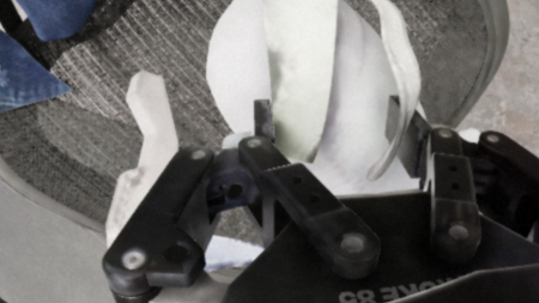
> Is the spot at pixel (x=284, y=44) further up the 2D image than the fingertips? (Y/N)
Y.
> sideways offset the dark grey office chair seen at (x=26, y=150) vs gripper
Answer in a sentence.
To line the gripper up with the dark grey office chair seen at (x=26, y=150), it needs to move 26.3 centimeters left.
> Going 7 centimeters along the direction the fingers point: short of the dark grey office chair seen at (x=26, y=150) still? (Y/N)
Y
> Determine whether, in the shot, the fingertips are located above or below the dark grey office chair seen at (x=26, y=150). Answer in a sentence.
The fingertips appear above the dark grey office chair seen at (x=26, y=150) in the shot.
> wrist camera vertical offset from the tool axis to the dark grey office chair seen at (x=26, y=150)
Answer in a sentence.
To bring the jaws onto the dark grey office chair seen at (x=26, y=150) vertically in the wrist view, the gripper should travel 11.0 centimeters down.
